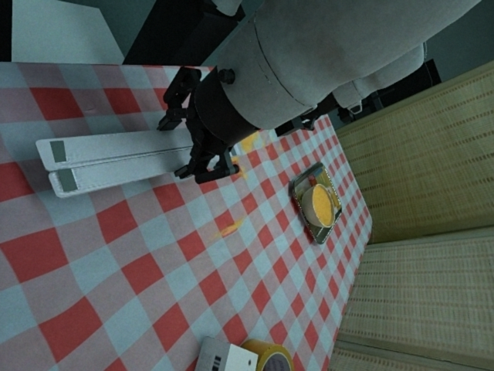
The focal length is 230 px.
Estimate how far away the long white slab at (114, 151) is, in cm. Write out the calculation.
Real size ~ 6.5 cm
Endpoints: (113, 133), (117, 185)
Apparent size = sqrt((117 - 113)**2 + (185 - 133)**2) = 52 px
Distance from the camera = focal length * real size / apparent size = 230 * 6.5 / 52 = 28.8 cm
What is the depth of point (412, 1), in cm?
11.7
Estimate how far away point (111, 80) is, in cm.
35.6
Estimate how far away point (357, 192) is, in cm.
100.7
